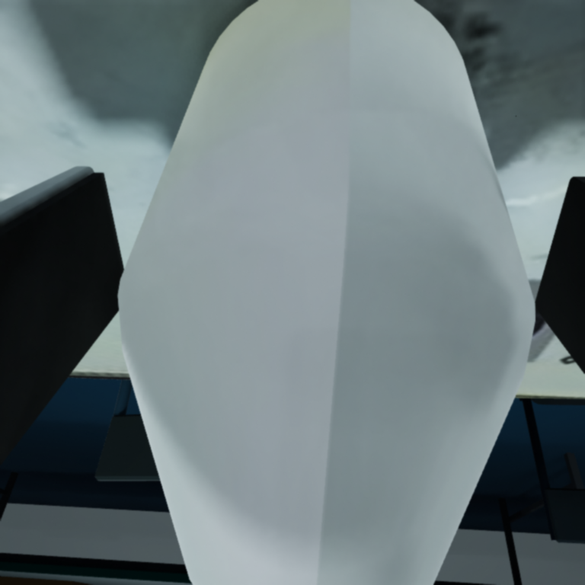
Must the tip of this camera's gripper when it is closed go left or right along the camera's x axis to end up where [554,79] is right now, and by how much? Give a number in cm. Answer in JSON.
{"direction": "right", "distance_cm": 6.2}

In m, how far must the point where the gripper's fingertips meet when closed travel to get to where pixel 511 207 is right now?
0.096

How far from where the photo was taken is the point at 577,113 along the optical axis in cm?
13.1

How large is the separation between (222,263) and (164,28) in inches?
3.53

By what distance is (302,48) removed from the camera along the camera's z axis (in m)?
0.082

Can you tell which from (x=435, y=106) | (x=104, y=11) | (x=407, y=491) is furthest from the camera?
(x=104, y=11)

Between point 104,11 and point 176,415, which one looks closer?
point 176,415

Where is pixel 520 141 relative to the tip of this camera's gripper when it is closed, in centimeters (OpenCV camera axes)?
(6.1, -3.5, 4.4)

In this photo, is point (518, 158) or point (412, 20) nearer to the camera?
point (412, 20)

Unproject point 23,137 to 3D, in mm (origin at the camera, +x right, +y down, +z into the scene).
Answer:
(-86, -50, 148)

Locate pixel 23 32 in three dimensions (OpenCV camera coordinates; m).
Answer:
(-0.070, -0.068, 0.120)

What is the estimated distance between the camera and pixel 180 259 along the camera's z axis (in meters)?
0.062

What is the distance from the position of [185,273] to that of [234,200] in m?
0.011

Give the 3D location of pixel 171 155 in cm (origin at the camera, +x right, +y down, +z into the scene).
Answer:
(-2.3, -2.6, 8.8)

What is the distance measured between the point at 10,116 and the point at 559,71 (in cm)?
15.8

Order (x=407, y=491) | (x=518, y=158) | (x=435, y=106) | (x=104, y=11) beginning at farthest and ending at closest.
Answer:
(x=518, y=158) → (x=104, y=11) → (x=435, y=106) → (x=407, y=491)

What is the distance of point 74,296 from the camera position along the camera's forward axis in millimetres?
81

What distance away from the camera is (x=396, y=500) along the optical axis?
5.4 centimetres

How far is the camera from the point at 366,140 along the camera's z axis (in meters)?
0.065

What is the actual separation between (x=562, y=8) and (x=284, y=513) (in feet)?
0.414

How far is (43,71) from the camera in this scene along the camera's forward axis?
0.424 ft

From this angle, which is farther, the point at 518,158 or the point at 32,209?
the point at 518,158

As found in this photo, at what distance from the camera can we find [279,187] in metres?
0.060

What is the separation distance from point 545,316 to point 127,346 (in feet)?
0.262

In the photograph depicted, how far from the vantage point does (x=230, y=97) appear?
8.0cm

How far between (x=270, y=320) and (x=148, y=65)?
0.103 m

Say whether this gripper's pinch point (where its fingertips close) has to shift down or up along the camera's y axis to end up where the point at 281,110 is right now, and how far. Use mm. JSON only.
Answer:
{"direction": "up", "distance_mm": 18}
